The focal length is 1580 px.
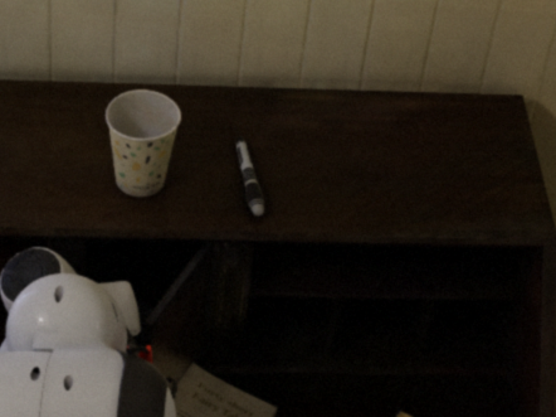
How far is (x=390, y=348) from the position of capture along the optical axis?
2.138 meters

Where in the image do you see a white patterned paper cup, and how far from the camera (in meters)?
[152,120], 1.941 meters

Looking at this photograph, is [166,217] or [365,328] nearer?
[166,217]

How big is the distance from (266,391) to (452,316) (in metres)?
0.294

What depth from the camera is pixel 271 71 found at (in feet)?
6.965

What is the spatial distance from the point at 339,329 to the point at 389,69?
0.358 metres

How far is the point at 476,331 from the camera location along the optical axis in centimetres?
217.2

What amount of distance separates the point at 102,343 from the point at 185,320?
0.577 metres

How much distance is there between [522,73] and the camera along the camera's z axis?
215.5 cm

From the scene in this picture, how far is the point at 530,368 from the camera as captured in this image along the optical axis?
2.012 m

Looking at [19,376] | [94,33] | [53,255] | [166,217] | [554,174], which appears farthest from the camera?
[554,174]

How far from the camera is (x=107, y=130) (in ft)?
6.633

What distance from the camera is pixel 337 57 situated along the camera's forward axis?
211.3 centimetres

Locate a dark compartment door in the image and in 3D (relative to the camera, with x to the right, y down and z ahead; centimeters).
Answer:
(186, 306), at (-11.2, 12.0, 194.4)

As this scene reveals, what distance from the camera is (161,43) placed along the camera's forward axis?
2076mm

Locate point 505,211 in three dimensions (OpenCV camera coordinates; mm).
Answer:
(286, 3, 1987)

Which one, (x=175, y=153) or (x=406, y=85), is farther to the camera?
(x=406, y=85)

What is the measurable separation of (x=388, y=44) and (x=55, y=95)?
0.444 m

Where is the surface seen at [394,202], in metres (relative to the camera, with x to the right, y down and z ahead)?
(0.146, -0.008, 1.980)
